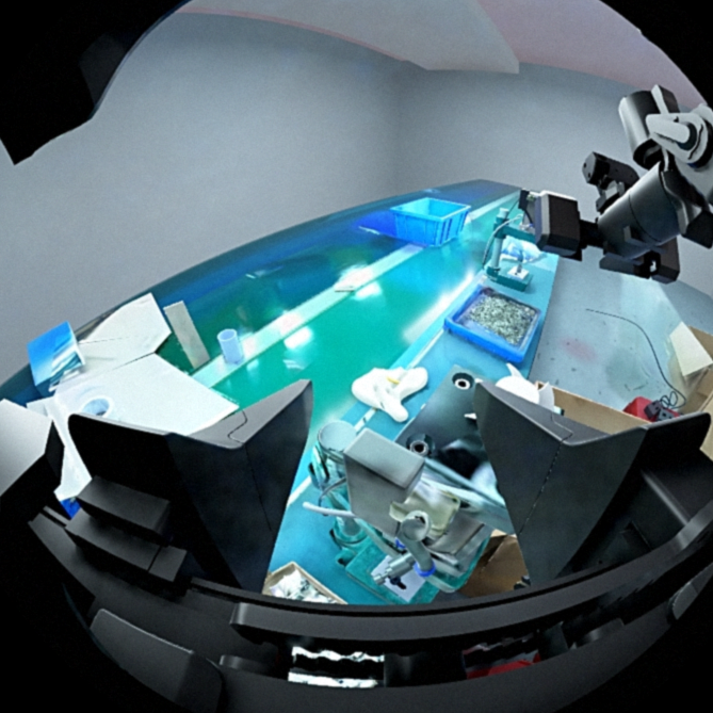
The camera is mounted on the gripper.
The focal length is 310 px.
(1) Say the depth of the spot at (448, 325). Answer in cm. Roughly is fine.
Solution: 81 cm.
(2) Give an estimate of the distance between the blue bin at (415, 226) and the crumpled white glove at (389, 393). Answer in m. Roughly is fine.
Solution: 1.00 m.
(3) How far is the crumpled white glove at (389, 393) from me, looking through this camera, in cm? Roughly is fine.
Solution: 65 cm.
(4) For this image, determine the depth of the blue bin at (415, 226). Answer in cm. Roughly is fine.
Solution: 135 cm.
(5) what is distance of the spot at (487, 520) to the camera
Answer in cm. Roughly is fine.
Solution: 12 cm.
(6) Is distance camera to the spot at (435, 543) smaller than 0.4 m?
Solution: Yes.
